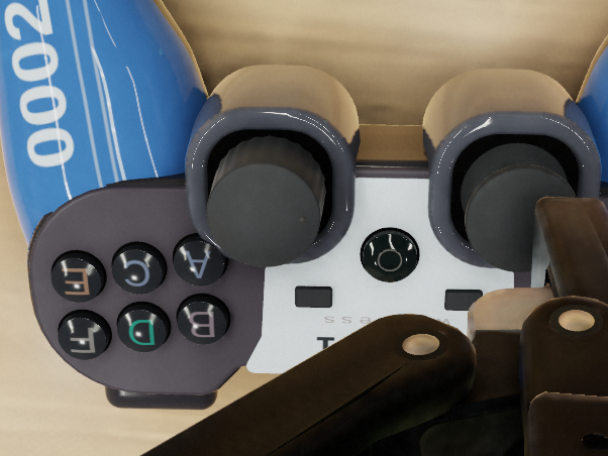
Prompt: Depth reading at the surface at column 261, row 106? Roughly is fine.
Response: about 18 cm

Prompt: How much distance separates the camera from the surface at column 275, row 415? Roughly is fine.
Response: about 10 cm

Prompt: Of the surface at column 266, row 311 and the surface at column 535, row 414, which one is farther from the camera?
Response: the surface at column 266, row 311

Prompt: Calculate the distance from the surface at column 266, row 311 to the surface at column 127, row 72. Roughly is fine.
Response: about 5 cm

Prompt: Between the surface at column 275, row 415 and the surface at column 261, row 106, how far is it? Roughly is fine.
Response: about 9 cm

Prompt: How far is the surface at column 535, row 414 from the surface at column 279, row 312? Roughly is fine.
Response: about 11 cm

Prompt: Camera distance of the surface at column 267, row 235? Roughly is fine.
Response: about 18 cm

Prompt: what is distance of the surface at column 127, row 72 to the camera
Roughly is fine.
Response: about 20 cm

